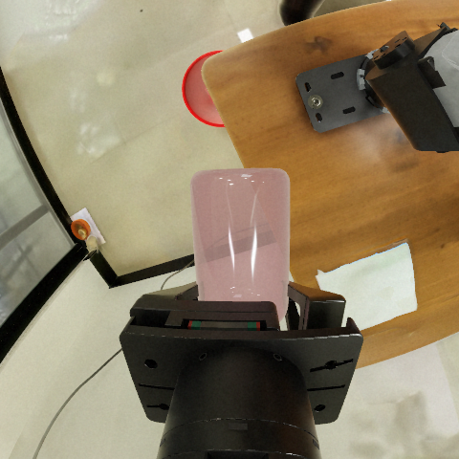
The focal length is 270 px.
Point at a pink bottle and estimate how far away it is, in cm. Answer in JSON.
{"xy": [240, 209], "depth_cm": 14.7}
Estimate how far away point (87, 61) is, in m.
0.878
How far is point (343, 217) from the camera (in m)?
0.342
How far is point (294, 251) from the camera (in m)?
0.372
